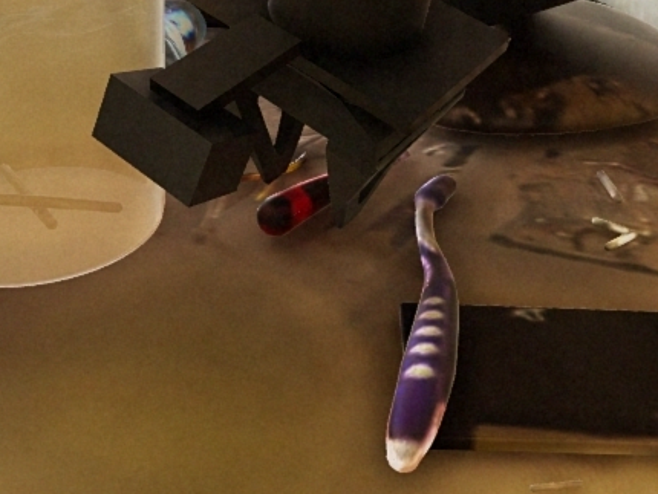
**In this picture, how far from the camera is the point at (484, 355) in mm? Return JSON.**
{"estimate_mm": 307}

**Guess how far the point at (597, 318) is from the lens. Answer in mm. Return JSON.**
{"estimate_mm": 327}

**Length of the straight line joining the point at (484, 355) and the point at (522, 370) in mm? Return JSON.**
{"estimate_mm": 14}

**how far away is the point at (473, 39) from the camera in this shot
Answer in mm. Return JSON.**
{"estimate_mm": 313}

